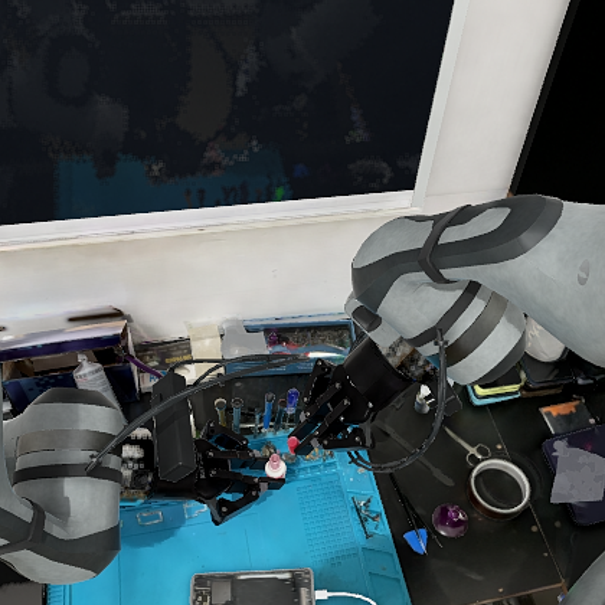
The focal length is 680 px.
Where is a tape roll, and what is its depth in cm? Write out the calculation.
Position in the image: (487, 464)
Endpoints: (476, 466), (521, 511)
Apparent size = sqrt((521 - 476)^2 + (511 - 466)^2) = 64 px
True size ≈ 8.9 cm
Depth = focal length * true size / apparent size = 680 * 8.9 / 64 = 94.6 cm
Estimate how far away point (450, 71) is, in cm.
85.3
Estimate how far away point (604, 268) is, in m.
0.40
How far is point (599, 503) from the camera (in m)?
0.99
